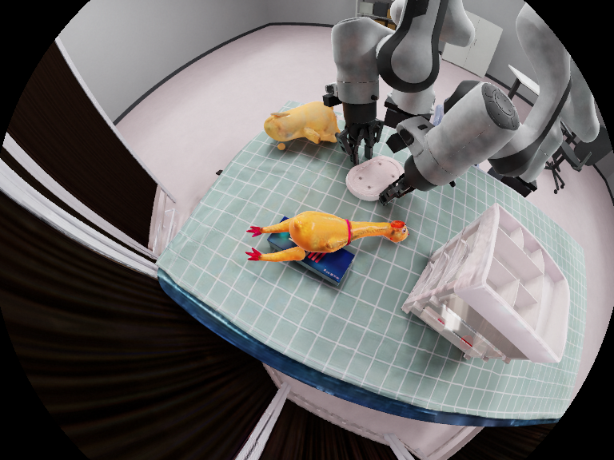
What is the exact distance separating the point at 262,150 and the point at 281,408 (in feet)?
2.90

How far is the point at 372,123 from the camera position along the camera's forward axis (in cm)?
45.1

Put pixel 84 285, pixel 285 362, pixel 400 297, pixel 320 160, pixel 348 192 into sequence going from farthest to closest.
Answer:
pixel 320 160, pixel 348 192, pixel 400 297, pixel 285 362, pixel 84 285

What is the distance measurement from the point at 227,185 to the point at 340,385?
522mm

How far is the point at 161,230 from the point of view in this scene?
1167mm

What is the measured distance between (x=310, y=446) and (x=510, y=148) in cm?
88.5

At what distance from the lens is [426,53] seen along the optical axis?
20.4 centimetres

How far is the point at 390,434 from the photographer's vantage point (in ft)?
2.42

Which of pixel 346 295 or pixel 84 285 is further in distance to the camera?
pixel 346 295

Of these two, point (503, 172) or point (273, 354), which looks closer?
point (503, 172)

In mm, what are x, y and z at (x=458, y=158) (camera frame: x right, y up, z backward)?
(207, 98, -237)

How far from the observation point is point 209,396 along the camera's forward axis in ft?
1.17

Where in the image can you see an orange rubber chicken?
(305, 228)

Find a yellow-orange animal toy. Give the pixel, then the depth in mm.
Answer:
(317,123), 493 mm

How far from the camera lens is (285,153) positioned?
0.56 metres

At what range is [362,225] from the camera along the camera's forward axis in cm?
39.7

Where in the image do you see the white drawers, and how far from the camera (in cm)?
(516, 314), 14.4 cm

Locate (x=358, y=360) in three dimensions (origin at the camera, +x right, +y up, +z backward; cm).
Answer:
(9.5, -24.2, -34.5)

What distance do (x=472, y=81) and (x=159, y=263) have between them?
0.71 metres

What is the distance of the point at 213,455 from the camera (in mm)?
216
